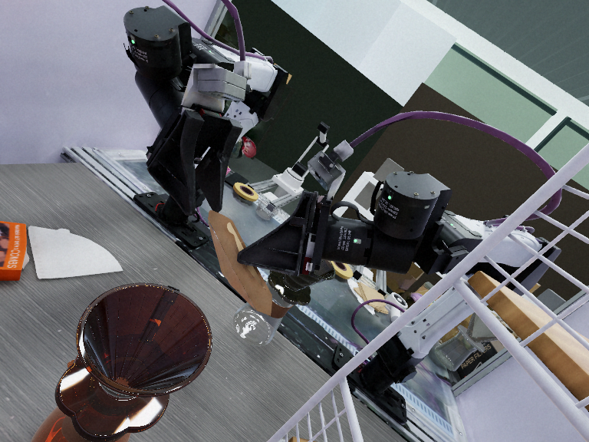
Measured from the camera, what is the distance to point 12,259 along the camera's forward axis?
1.333 feet

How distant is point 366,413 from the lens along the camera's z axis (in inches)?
23.42

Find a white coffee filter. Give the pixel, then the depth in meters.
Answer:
(80, 258), 0.494 meters

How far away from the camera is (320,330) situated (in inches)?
28.10

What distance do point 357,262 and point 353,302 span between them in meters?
0.634

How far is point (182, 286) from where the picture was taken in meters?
0.578

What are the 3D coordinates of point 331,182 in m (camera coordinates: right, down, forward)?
(0.048, -0.050, 0.371)

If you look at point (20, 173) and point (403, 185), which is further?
point (20, 173)

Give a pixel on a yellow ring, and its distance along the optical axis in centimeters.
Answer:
(249, 194), 107.0 centimeters

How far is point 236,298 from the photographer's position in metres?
0.643

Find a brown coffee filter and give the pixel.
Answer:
(231,273)

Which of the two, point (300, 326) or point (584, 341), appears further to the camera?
point (300, 326)

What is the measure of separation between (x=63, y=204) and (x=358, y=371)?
71.8 cm

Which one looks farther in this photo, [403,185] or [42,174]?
[42,174]

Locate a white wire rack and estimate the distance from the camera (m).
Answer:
(516,219), 0.114 m

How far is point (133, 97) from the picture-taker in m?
0.790

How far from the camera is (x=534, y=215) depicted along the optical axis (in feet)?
1.007

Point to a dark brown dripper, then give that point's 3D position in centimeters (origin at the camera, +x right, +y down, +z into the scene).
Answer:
(174, 330), at (-11.8, 10.8, 28.4)

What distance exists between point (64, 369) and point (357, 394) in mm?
535

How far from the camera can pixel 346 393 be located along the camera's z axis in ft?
0.502

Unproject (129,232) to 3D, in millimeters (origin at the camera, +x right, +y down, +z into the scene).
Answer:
(-349, 25, 612)

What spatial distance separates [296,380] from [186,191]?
42.0cm
